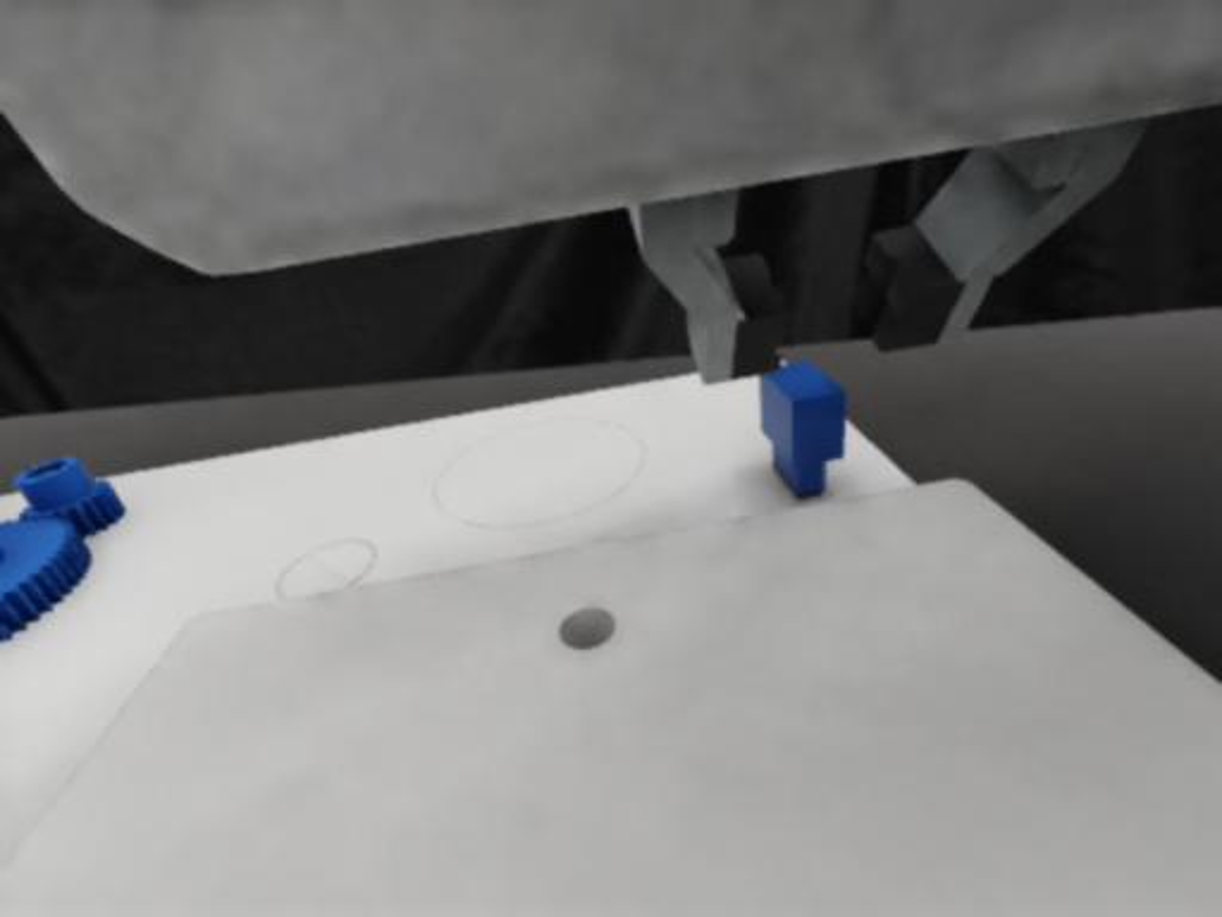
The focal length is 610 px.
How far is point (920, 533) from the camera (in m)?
0.104
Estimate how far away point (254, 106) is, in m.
0.061
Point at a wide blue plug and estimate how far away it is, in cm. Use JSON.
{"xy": [798, 411], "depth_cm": 12.9}
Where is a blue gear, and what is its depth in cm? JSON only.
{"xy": [60, 490], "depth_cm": 17.5}
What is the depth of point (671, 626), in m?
0.094
